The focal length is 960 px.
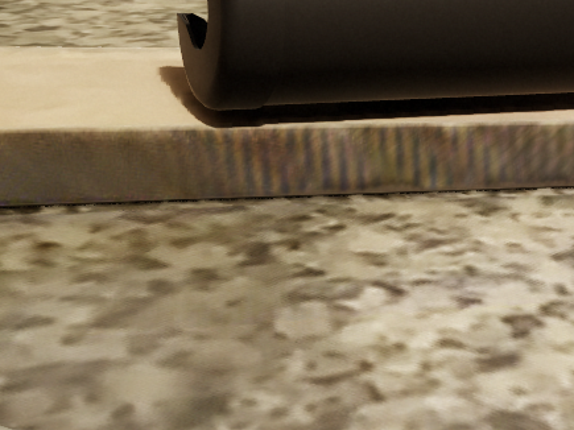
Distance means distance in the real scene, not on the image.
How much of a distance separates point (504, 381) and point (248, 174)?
94 millimetres

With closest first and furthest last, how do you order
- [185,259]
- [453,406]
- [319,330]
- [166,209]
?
[453,406] < [319,330] < [185,259] < [166,209]

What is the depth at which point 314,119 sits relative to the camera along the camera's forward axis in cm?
25.9

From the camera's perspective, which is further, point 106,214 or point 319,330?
point 106,214

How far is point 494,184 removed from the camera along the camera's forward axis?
0.278 metres

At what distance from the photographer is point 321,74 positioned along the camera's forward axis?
244 millimetres

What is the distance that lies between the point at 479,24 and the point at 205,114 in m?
0.076

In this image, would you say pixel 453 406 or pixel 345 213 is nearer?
pixel 453 406

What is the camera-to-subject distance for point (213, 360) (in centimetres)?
19.2

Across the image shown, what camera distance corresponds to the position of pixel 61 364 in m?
0.186

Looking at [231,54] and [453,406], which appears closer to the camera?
[453,406]

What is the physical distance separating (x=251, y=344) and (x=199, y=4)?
0.283 m

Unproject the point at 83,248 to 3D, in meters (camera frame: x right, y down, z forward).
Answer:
(-0.048, 0.008, 0.228)

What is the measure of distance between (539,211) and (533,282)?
43mm

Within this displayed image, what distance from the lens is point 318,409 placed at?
0.591 ft

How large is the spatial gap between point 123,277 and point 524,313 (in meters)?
0.092

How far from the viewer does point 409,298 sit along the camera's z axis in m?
0.220

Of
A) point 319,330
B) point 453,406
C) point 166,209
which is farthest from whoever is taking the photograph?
point 166,209

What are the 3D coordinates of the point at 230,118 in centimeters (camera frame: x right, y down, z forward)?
(-1.5, -2.6, 25.4)

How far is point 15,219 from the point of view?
0.239 metres

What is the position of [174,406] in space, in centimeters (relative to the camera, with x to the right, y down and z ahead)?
(-2.1, 3.5, 17.7)

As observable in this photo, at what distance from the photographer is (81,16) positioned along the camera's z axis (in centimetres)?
41.3

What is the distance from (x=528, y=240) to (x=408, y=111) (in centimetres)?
5.0
